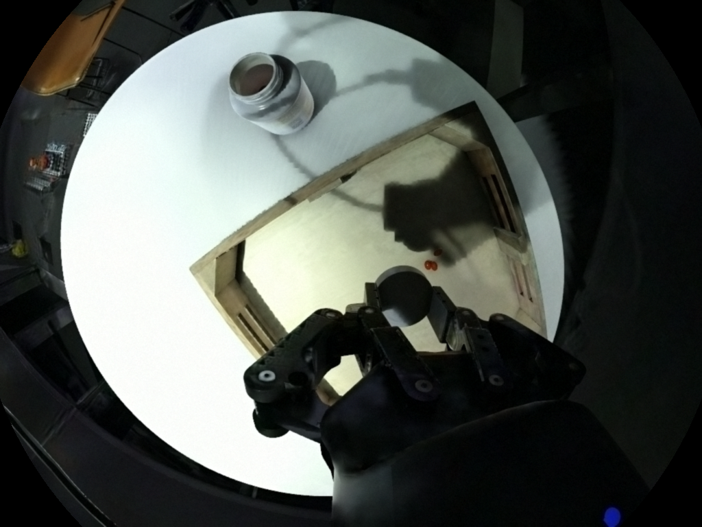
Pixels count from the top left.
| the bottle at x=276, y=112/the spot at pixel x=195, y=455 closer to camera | bottle at x=276, y=112 |
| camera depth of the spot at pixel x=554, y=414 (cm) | 3 |
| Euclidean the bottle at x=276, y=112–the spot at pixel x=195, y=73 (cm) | 17 |
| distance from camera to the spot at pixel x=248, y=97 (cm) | 13 |
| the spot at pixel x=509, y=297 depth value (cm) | 27 |
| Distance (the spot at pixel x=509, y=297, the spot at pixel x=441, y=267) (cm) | 11 |
